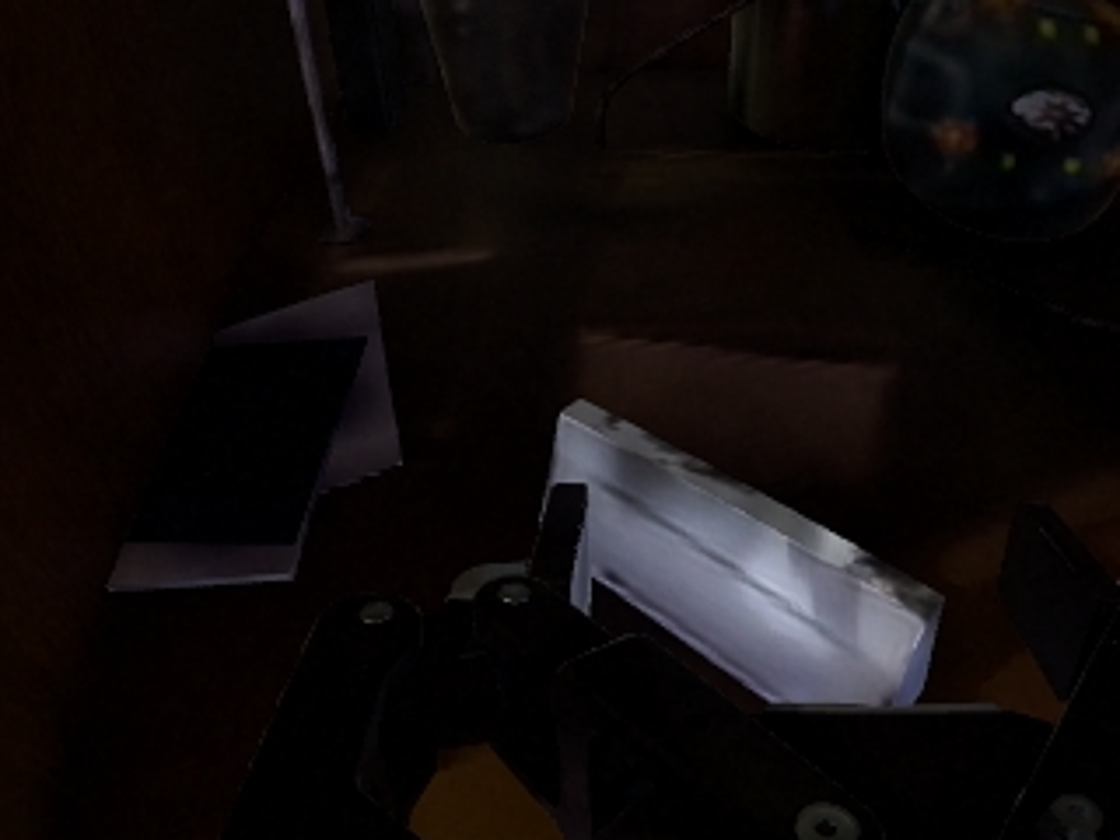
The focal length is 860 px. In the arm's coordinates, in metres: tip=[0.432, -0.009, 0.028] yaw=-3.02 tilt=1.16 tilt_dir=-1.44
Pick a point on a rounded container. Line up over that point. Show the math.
Rounded container: at (999, 68)
Where the gripper would land: (781, 586)
Error right in the picture ≈ 0.077 m
Error up in the picture ≈ 0.152 m
Picture right, in the arm's axes = (cos(yaw), sin(yaw)) = (cos(-3.02), sin(-3.02)) = (-0.993, -0.121)
Picture up, in the arm's axes = (-sin(yaw), cos(yaw)) = (0.121, -0.993)
Move = error right × picture right + error up × picture up = 0.077 × (-0.993, -0.121) + 0.152 × (0.121, -0.993) = (-0.058, -0.160) m
New position = tip + move = (0.432, -0.009) + (-0.058, -0.160) = (0.374, -0.169) m
Length of the move = √((-0.058)² + (-0.160)²) = 0.170 m
Lined up before the move (within 0.02 m)? 0.170 ≥ 0.02, so no
